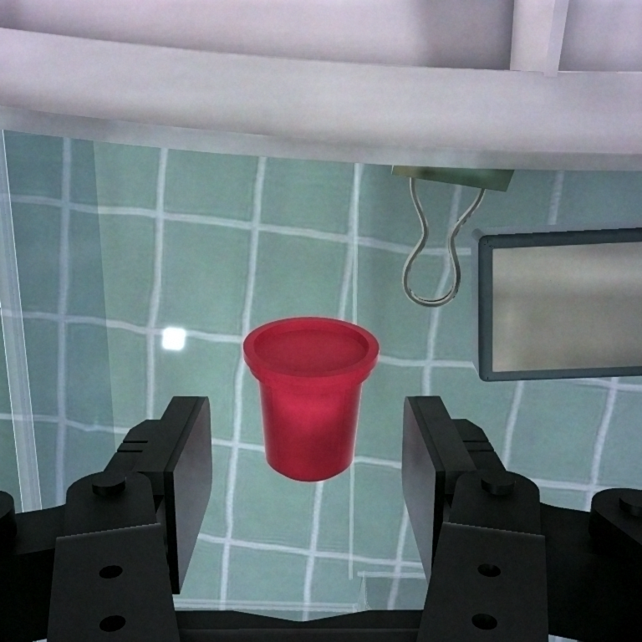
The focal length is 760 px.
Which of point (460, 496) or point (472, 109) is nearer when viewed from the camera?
point (472, 109)

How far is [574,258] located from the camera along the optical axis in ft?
0.522

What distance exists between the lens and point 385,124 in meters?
0.089

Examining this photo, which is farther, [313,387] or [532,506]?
[313,387]

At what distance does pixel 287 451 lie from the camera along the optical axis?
165 millimetres

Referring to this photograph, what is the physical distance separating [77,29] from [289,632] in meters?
0.086

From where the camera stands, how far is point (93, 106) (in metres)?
0.091

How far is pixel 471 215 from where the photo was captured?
0.168m

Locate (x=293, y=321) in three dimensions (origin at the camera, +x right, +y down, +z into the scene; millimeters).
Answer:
(-6, 0, 176)

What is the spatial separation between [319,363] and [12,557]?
76 millimetres

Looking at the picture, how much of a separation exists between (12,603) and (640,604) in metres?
0.086

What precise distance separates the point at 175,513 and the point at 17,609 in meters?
0.026

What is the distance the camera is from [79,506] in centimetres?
10.5

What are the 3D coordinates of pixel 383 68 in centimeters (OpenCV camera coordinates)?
(0.7, -3.0, 8.8)

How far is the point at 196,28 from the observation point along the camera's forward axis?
0.352ft

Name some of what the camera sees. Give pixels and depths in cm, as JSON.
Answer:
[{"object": "green binder clip", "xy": [449, 176], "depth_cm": 16.5}]

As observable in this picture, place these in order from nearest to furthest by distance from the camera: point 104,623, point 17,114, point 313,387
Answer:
point 104,623 < point 17,114 < point 313,387

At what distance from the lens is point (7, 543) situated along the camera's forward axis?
10.4 centimetres
